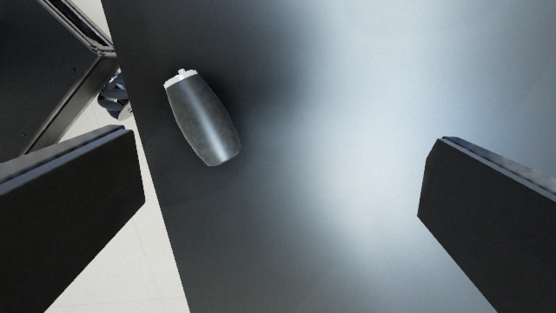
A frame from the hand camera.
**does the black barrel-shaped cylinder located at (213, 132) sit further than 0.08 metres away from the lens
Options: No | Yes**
Yes

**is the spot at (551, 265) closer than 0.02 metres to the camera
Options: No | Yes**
No

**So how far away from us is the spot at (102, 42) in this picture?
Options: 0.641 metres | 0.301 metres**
0.641 metres

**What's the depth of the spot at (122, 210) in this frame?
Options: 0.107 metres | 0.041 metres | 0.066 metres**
0.066 metres

